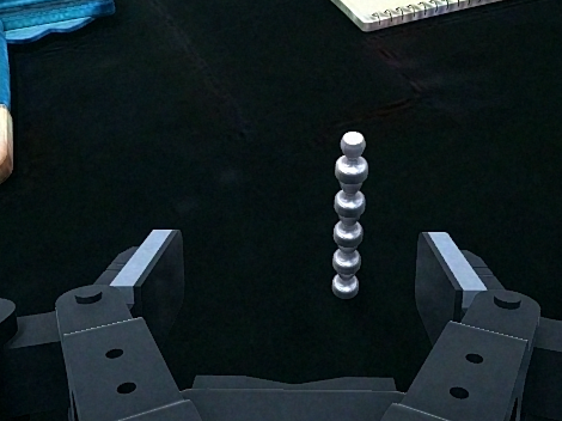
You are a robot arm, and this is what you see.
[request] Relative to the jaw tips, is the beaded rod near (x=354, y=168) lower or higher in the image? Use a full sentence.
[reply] In the image, the beaded rod near (x=354, y=168) appears higher than the jaw tips.
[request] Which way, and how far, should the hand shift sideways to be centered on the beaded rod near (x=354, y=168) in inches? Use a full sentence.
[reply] The lateral offset of the beaded rod near (x=354, y=168) from the gripper fingertips is 0.7 inches to the right.
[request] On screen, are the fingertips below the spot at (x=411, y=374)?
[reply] No.
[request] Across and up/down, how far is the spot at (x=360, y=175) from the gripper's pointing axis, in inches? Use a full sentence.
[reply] The alignment correction needed for the spot at (x=360, y=175) in gripper coordinates is 0.8 inches to the right and 0.7 inches up.
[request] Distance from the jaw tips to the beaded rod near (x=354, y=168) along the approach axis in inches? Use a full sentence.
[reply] The fingertips would draw even with the beaded rod near (x=354, y=168) after a forward move of 1.2 inches.
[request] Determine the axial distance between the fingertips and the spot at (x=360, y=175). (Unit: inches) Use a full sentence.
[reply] Ignoring sideways offset, the spot at (x=360, y=175) is ahead of the fingertips along the gripper's axis by 1.2 inches.
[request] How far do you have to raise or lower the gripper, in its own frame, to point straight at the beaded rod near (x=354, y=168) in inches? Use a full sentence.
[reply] According to the wrist camera, the beaded rod near (x=354, y=168) sits relative to the claw's center line at 0.8 inches up.
